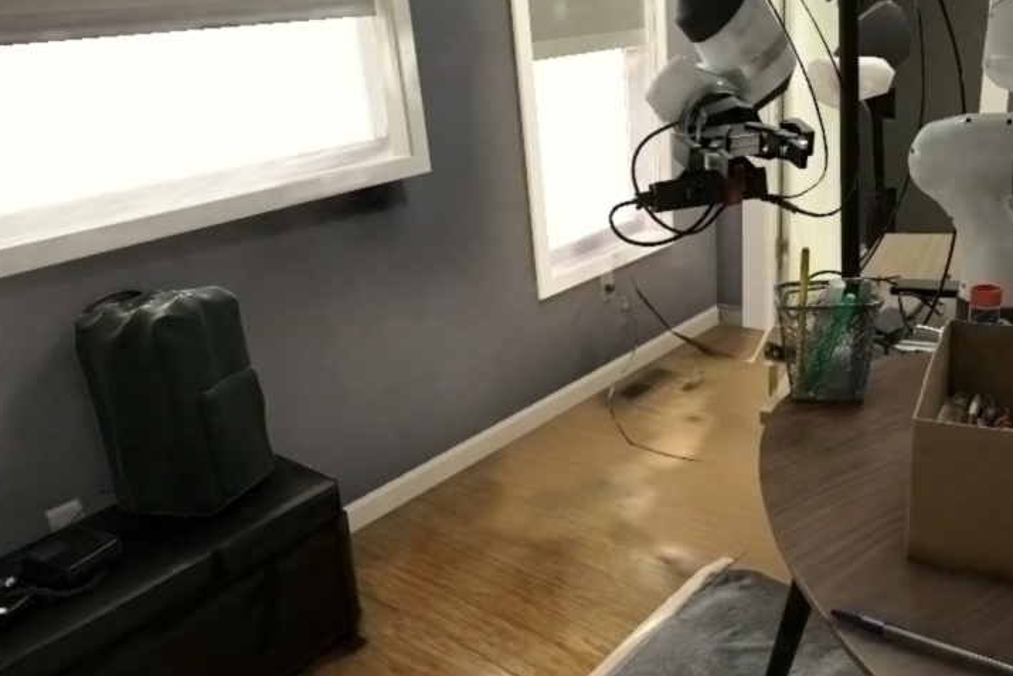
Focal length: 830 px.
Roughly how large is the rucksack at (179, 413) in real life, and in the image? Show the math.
Actual size ≈ 53.5 cm
Edges: (147, 290), (207, 515)
Size in pixels = √((207 − 147)² + (515 − 290)²) = 233 px
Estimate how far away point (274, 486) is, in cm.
193.9
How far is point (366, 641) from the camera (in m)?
2.056
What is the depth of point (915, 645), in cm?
50.9
